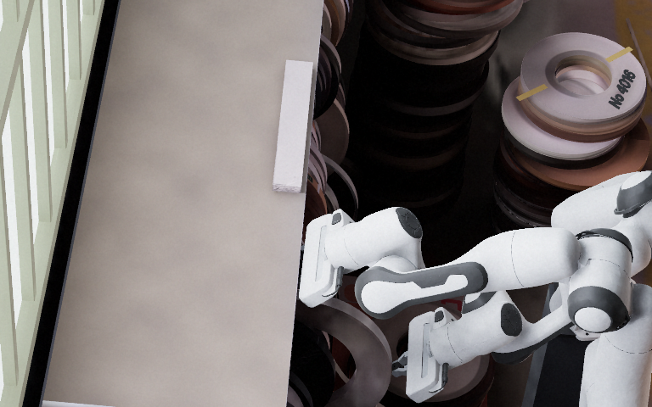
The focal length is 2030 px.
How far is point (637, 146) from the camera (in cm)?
583.2
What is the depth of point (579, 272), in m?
3.762
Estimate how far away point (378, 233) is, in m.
3.867
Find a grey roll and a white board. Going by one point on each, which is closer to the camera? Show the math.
Grey roll: pixel (330, 163), depth: about 509.3 cm
White board: pixel (292, 175), depth: about 411.8 cm
Depths: 411.8 < 509.3
Closer: white board
